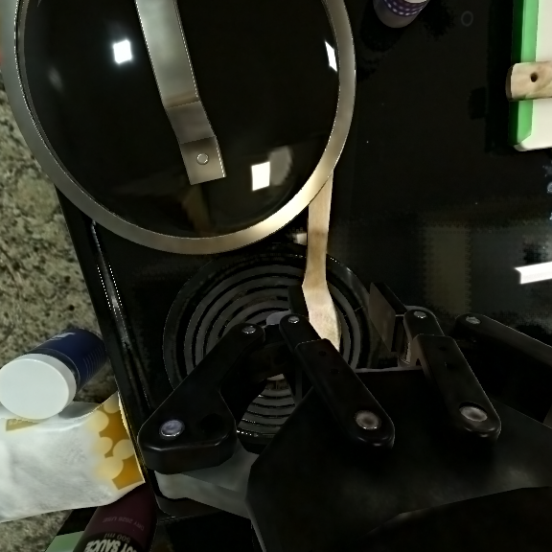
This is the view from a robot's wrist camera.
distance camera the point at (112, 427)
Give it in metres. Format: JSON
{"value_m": 0.322}
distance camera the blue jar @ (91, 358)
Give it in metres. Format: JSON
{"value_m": 0.333}
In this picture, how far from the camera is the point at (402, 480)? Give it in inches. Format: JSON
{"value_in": 2.3}
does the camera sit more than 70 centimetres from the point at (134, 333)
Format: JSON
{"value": false}
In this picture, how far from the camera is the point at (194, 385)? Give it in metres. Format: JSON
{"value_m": 0.086}
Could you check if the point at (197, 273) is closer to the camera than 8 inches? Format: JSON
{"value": false}
